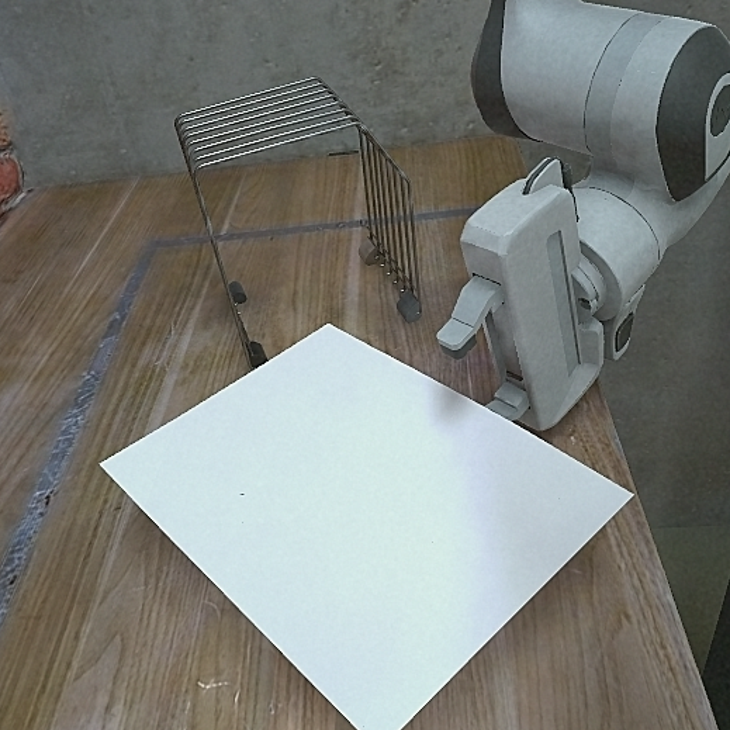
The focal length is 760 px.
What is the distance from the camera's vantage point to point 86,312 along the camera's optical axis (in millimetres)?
855

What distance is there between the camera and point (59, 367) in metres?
0.776

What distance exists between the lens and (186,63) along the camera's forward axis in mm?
1051

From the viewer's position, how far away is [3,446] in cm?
68.8

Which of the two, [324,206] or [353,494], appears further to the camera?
[324,206]

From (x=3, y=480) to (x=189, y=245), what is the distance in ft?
1.319

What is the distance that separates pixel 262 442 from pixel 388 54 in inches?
27.76

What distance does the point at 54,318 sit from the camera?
0.854 m

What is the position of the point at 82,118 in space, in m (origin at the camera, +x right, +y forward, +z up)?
(-0.414, 1.101, 0.361)

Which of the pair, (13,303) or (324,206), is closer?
(13,303)

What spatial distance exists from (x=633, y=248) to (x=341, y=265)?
0.406 m

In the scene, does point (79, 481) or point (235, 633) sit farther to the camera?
point (79, 481)

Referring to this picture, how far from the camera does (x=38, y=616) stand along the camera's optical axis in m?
0.538

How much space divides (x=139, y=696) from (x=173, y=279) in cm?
52.1

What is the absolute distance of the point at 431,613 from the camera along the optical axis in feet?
1.353

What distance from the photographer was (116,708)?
0.478m

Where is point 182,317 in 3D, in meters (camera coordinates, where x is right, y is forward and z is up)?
(-0.199, 0.825, 0.052)
